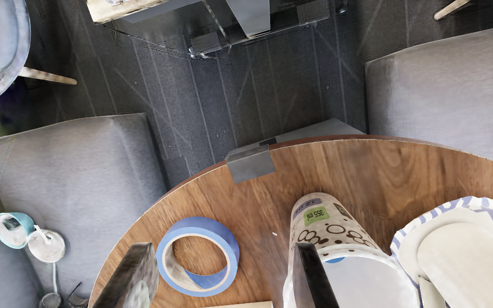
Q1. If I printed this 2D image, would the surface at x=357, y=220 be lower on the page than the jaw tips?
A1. No.

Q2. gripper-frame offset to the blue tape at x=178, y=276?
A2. 7.7 cm to the left / 18.0 cm down / 15.6 cm forward.

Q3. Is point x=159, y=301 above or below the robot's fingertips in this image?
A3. Below.

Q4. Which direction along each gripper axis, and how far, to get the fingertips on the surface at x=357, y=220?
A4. 13.7 cm to the right / 10.0 cm down / 16.0 cm forward.

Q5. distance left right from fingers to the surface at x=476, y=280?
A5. 20.4 cm to the right.

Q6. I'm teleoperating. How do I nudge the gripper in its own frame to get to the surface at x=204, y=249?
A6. 4.5 cm to the left / 15.2 cm down / 17.3 cm forward.

